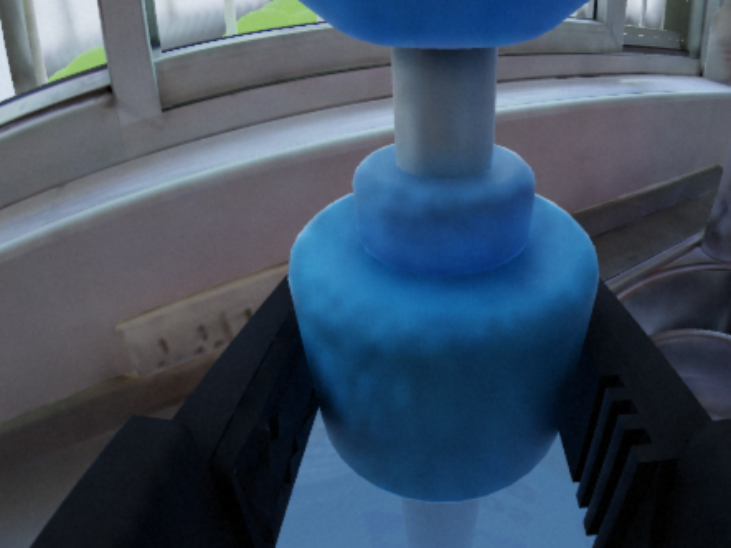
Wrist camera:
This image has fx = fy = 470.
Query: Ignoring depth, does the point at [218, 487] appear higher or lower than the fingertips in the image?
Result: Lower.
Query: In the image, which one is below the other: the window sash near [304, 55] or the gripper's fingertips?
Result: The gripper's fingertips.
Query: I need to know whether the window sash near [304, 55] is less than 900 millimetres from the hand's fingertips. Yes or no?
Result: Yes.
